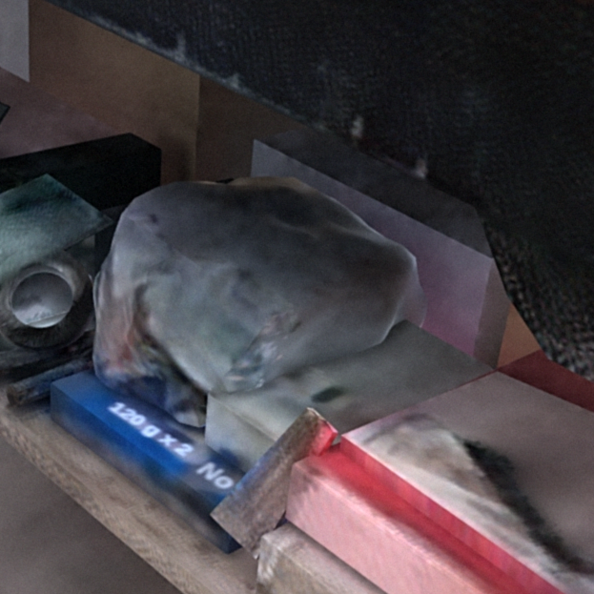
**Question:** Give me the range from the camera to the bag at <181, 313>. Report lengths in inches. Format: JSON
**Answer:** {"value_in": 31.2}

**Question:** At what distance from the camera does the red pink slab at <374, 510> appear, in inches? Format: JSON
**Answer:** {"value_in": 26.0}

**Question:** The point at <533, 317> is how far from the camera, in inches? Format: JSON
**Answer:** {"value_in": 19.8}

